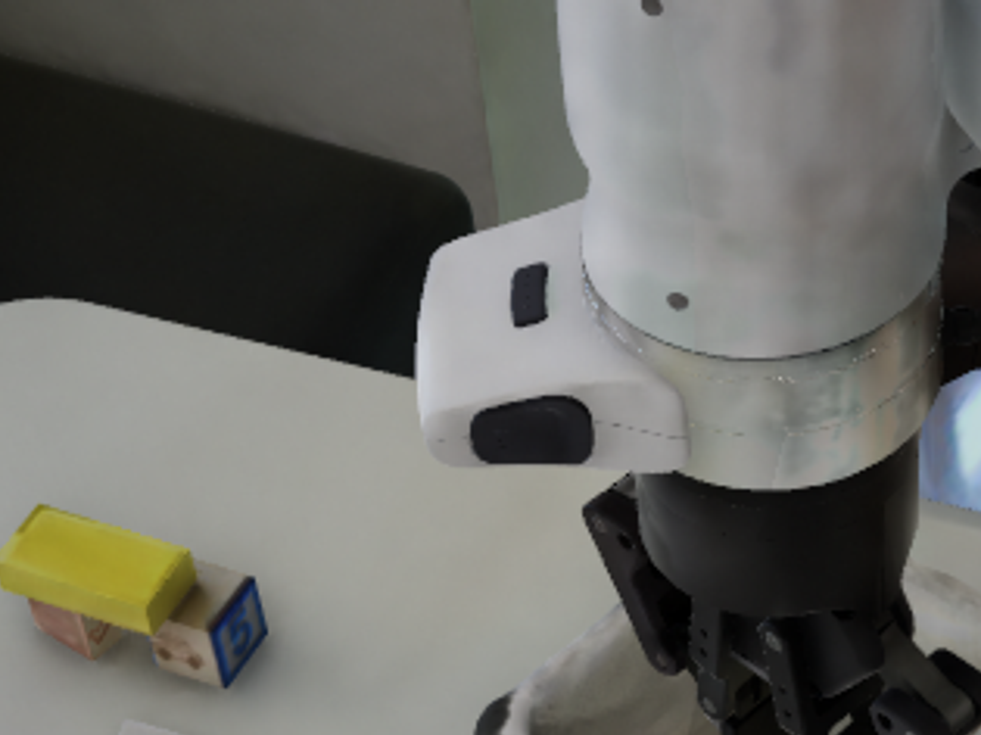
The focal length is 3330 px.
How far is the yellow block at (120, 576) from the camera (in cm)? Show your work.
Actual size ≈ 6.3 cm
Edge pixels: (6, 542), (183, 596)
Apparent size = √((183 - 6)² + (596 - 542)²) = 185 px
Distance = focal length × actual size / apparent size = 3330 × 6.3 / 185 = 113.4 cm
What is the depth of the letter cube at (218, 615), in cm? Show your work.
Actual size ≈ 4.1 cm
Edge pixels: (183, 675), (244, 573)
Apparent size = √((244 - 183)² + (675 - 573)²) = 119 px
Distance = focal length × actual size / apparent size = 3330 × 4.1 / 119 = 114.7 cm
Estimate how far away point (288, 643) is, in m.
1.139
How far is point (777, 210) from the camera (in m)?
0.744
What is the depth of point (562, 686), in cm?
100.2
